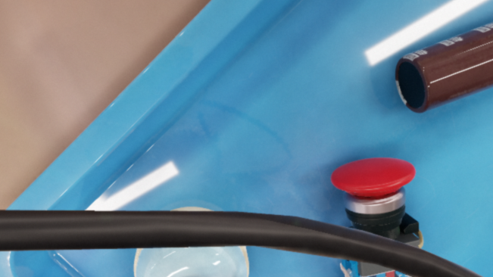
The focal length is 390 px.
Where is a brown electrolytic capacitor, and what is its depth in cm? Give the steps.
Position in the image: (473, 70)
Edges: (469, 31), (491, 88)
Apparent size = sqrt((491 - 469)**2 + (88 - 31)**2) = 61 px
Physical size ~ 2.9 cm
Distance = focal length * physical size / apparent size = 390 * 2.9 / 61 = 18.5 cm
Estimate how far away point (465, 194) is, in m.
0.22
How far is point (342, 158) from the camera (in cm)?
21.6
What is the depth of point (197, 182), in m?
0.22
